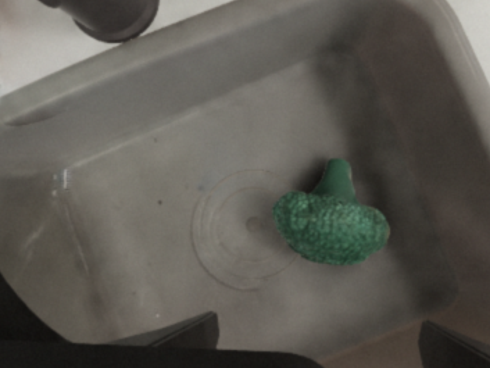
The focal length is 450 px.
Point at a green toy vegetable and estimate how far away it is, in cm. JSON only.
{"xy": [338, 232], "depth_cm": 18.8}
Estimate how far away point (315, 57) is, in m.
0.241
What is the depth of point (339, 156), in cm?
23.9
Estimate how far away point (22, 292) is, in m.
0.207
